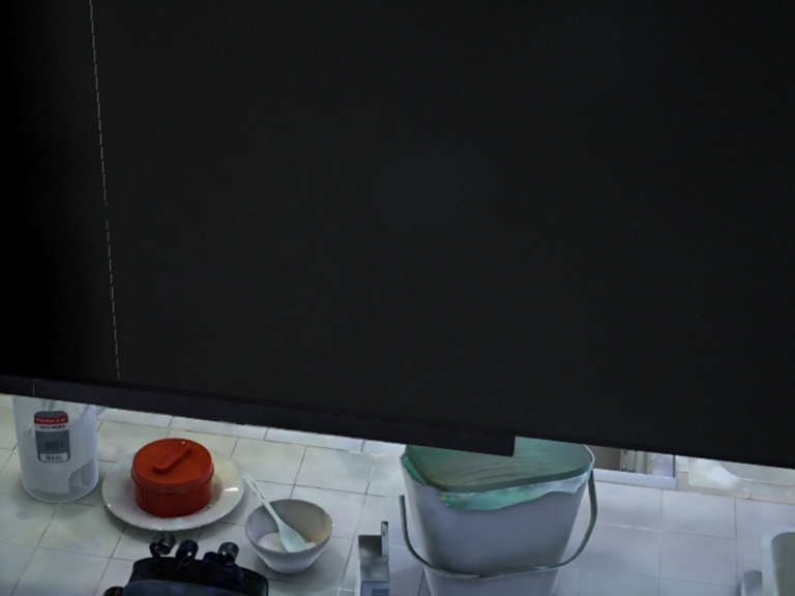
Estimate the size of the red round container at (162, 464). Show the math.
Real size ≈ 11.8 cm
Edge pixels: (132, 477), (212, 477)
Apparent size = 212 - 132 = 80 px
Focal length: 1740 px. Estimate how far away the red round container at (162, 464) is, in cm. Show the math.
Depth = focal length × real size / apparent size = 1740 × 11.8 / 80 = 256.6 cm
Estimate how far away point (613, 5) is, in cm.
168.6
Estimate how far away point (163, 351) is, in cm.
197.8
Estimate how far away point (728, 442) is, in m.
1.92
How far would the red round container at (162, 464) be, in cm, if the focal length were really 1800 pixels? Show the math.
Depth = focal length × real size / apparent size = 1800 × 11.8 / 80 = 265.5 cm
